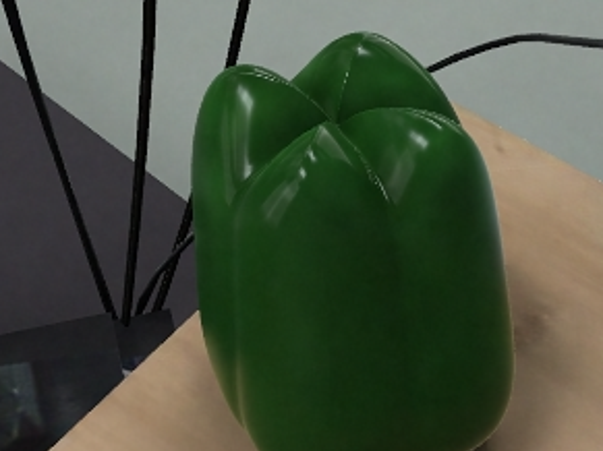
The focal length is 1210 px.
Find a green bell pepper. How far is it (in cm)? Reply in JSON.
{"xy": [357, 226], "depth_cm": 23.1}
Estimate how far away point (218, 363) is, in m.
0.268
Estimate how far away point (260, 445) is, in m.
0.266
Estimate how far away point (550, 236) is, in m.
0.339
